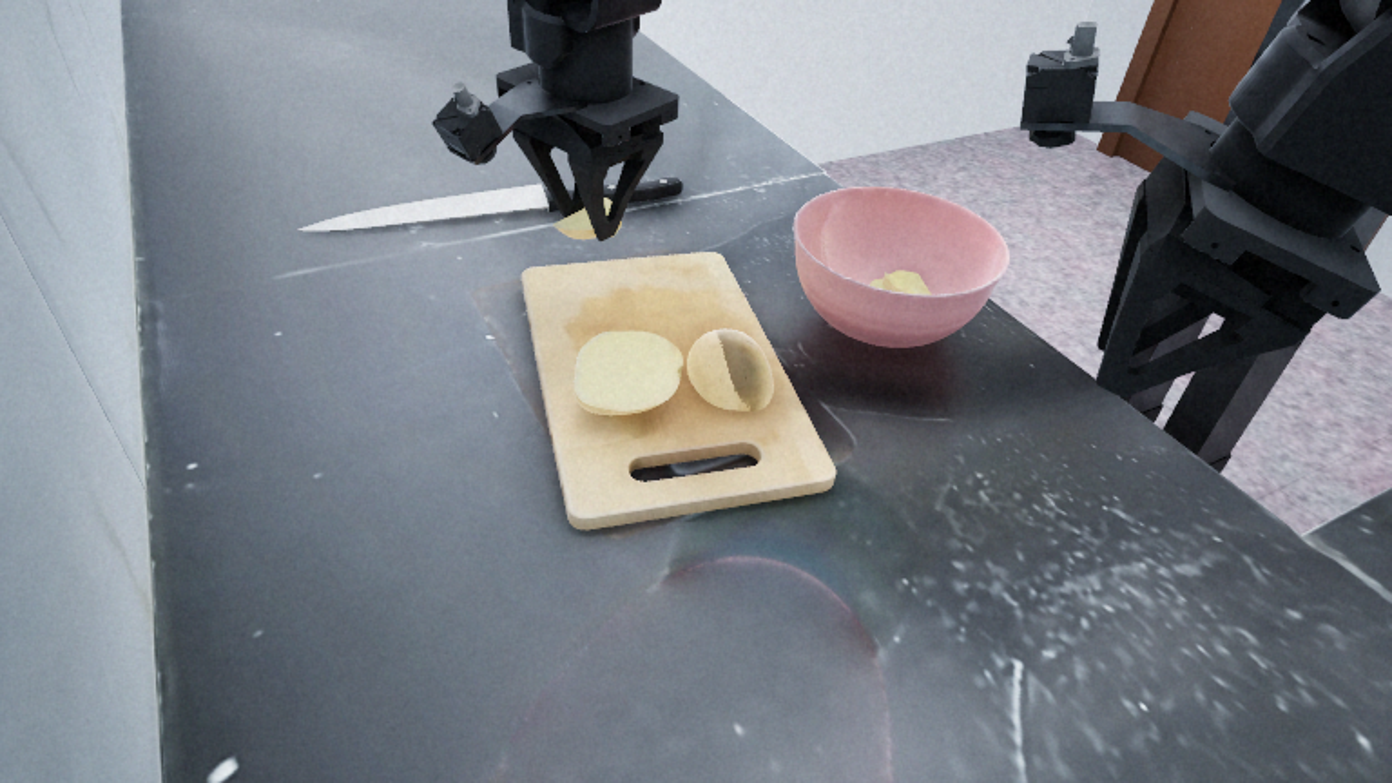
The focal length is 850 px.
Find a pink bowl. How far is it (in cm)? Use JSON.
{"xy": [836, 267], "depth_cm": 66.1}
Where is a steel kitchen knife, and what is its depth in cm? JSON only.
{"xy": [399, 216], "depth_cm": 71.0}
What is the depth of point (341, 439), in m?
0.514
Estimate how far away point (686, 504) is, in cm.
47.8
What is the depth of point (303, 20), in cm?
107.2
